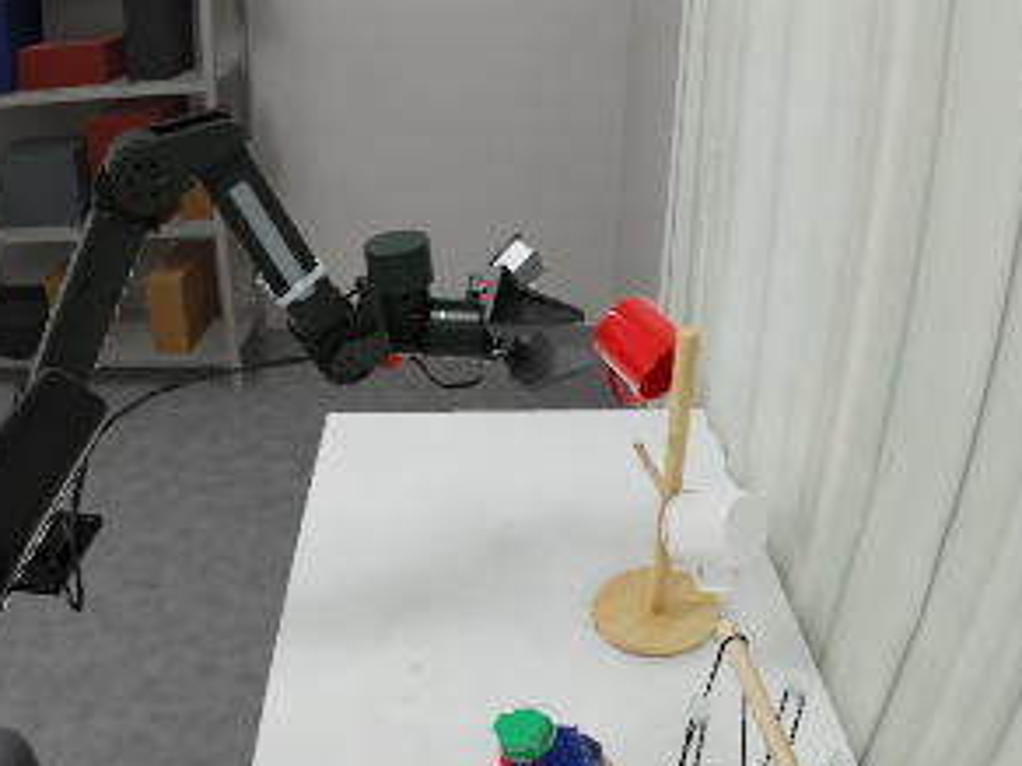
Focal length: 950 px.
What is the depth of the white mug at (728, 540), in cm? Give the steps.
True size ≈ 8.8 cm
Edges: (665, 540), (765, 540)
Size in pixels = 765 - 665 = 100 px
Distance = focal length · true size / size in pixels = 950 · 8.8 / 100 = 83.6 cm
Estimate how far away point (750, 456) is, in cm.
110.9
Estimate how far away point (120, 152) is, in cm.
67.7
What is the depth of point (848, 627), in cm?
79.9
